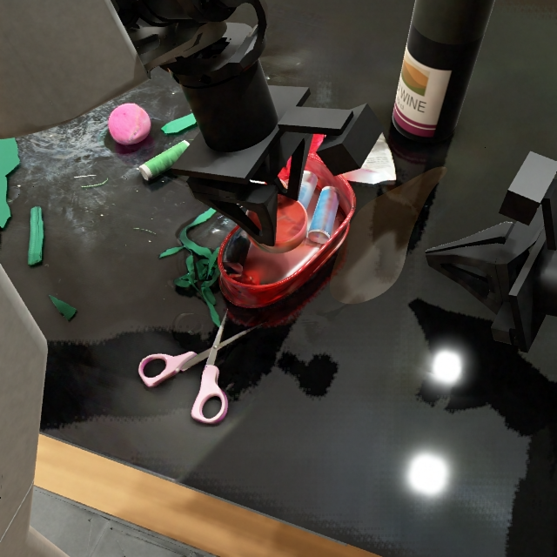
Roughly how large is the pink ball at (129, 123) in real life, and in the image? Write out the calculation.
True size: about 4.5 cm
Endpoints: (114, 139), (144, 108)
Size in the image = sqrt((144 - 114)^2 + (139 - 108)^2) = 43 px
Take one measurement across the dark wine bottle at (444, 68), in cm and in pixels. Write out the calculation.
True size: about 6.8 cm
Endpoints: (402, 60), (472, 74)
Size in the image = sqrt((472 - 402)^2 + (74 - 60)^2) = 71 px
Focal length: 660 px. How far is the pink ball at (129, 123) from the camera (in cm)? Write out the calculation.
Distance from the camera = focal length * true size / size in the image = 660 * 4.5 / 43 = 69.1 cm
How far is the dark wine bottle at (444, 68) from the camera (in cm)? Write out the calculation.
Distance from the camera = focal length * true size / size in the image = 660 * 6.8 / 71 = 63.2 cm
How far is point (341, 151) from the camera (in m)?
0.423
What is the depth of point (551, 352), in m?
0.561
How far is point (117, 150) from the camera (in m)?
0.689
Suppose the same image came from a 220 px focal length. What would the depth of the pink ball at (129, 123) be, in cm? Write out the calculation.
Distance from the camera = focal length * true size / size in the image = 220 * 4.5 / 43 = 23.0 cm
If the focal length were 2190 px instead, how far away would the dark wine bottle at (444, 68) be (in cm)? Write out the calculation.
Distance from the camera = focal length * true size / size in the image = 2190 * 6.8 / 71 = 209.7 cm
